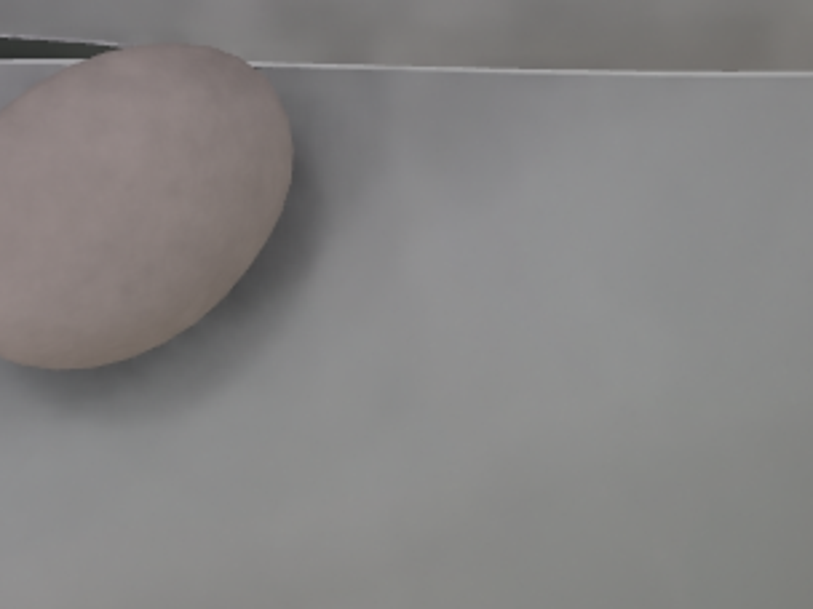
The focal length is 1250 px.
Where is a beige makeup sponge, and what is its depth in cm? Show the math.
Position in the image: (94, 198)
Endpoints: (10, 103), (213, 305)
Size in the image = √((213 − 10)² + (305 − 103)²) = 286 px
Real size ≈ 4.3 cm
Distance = focal length × real size ÷ size in the image = 1250 × 4.3 ÷ 286 = 18.8 cm
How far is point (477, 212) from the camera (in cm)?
22.1
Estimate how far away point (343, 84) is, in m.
0.220
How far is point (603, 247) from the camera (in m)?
0.222
